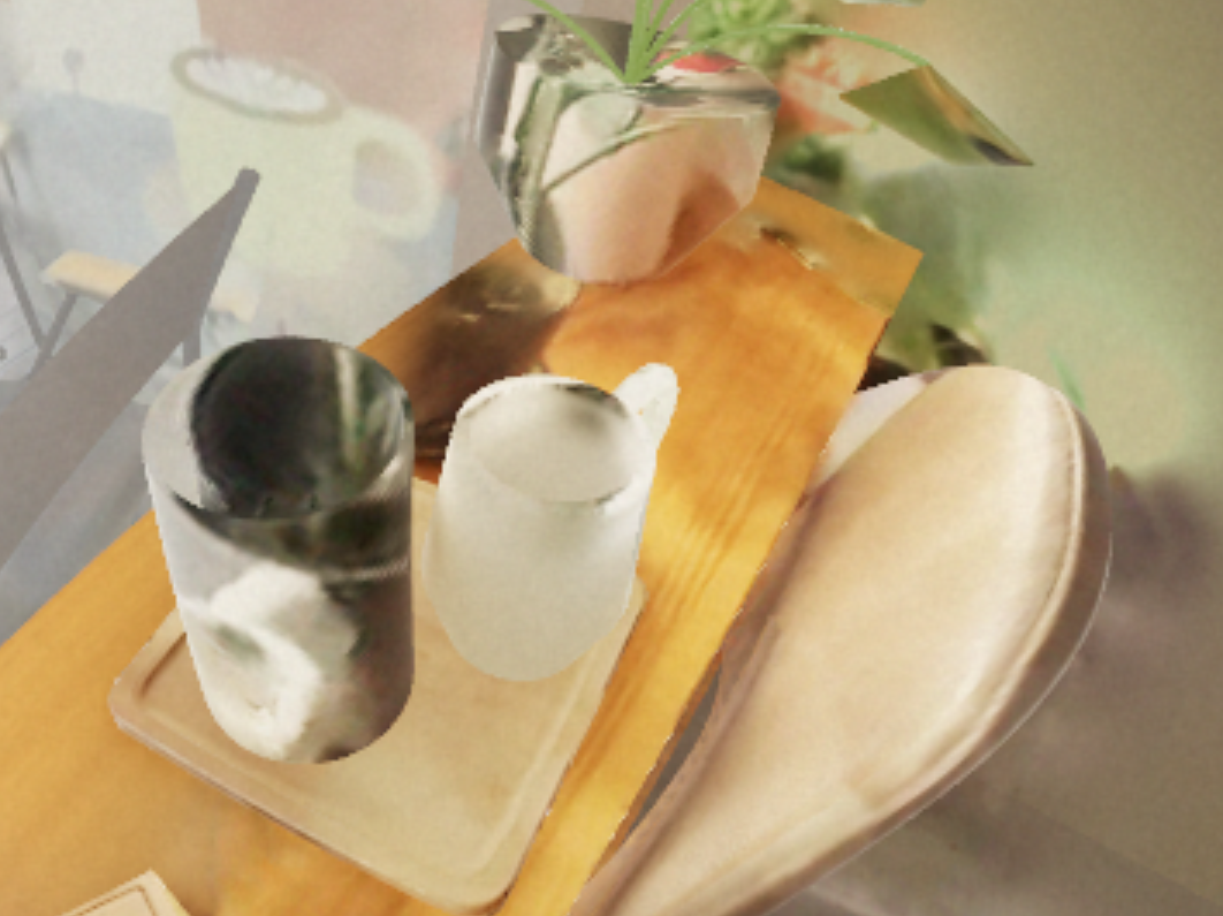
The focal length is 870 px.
Q: How long does the white jug @ [530, 606] measure from end to end? Give it in m.
A: 0.134
Q: Need the closer of the broad leaf plant @ [571, 101] and the white jug @ [530, 606] to the camera.
A: white jug
Q: Straight-line distance, the cylindrical container @ [316, 444] to the white jug @ [530, 606]? Give it in m.
A: 0.108
Q: What width must the gripper clear to close on the white jug @ [530, 606]? Give it in m.
A: 0.083
